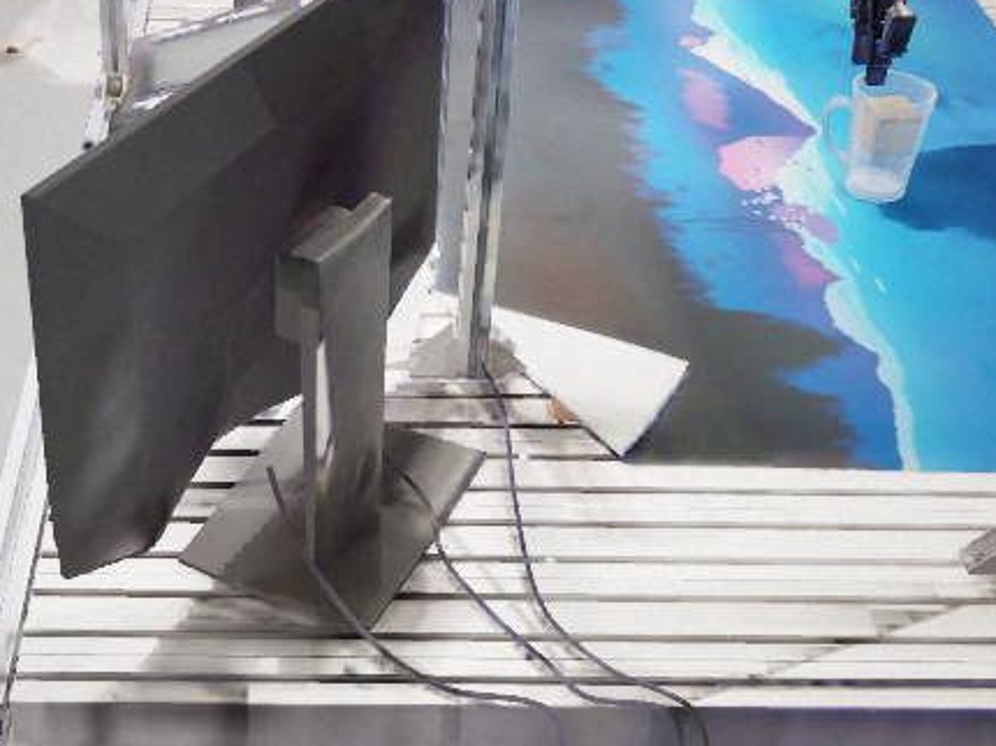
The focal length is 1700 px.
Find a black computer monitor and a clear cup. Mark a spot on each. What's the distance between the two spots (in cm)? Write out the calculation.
Black computer monitor: pixel (242, 195), depth ≈ 120.3 cm
Clear cup: pixel (876, 170), depth ≈ 190.6 cm
Difference across the image ≈ 67.4 cm
Depth difference = 190.6 − 120.3 = 70.3 cm
Total distance = √(difference across the image² + depth difference²) = √(67.4² + 70.3²) = 97.4 cm
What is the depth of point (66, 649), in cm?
131.4
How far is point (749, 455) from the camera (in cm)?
153.8
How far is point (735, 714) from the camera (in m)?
1.282
